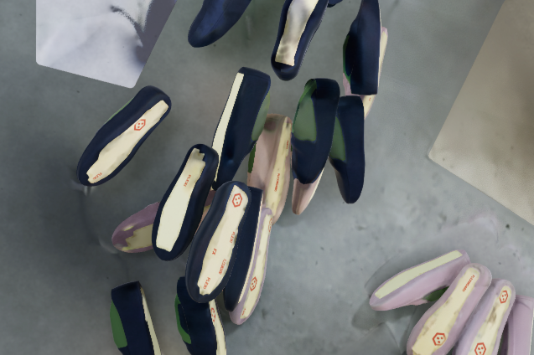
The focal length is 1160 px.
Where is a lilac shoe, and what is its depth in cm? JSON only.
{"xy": [469, 286], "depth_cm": 244.2}
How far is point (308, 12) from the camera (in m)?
2.445
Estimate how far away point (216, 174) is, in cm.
239.9
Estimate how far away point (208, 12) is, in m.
2.515
